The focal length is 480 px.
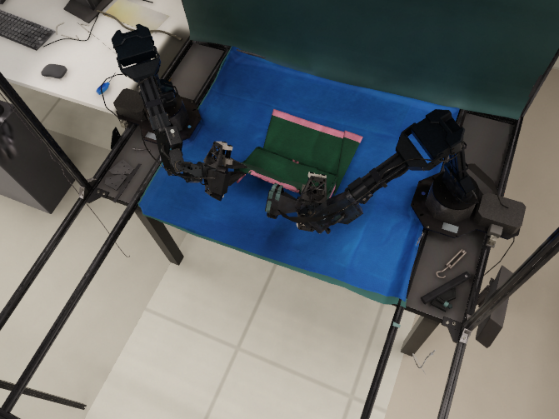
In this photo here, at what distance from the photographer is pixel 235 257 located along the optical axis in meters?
2.200

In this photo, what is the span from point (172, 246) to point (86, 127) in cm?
105.2

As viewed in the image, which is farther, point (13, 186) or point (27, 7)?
point (13, 186)

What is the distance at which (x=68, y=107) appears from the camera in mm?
2727

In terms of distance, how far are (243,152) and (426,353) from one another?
111.0 cm

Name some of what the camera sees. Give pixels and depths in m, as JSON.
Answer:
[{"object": "note", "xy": [127, 11], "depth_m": 1.987}, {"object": "keyboard", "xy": [24, 32], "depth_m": 1.952}]

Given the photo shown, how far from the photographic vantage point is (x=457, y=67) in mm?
1474

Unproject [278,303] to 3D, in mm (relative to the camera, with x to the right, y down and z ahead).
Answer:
(-4, 412, 2080)

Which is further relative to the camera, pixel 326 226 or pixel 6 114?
pixel 6 114

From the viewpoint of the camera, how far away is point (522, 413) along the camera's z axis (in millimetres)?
1806

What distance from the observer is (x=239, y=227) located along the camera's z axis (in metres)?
1.444

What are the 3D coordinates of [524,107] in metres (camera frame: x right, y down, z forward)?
(0.760, -0.317, 1.502)

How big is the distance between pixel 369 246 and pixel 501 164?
50.2 centimetres

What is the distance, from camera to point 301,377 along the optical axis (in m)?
1.923

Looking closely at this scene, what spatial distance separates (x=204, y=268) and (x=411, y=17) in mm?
1351

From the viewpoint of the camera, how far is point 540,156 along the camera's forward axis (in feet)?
7.696

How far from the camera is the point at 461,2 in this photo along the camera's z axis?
1295 millimetres

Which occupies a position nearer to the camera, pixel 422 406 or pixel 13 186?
pixel 422 406
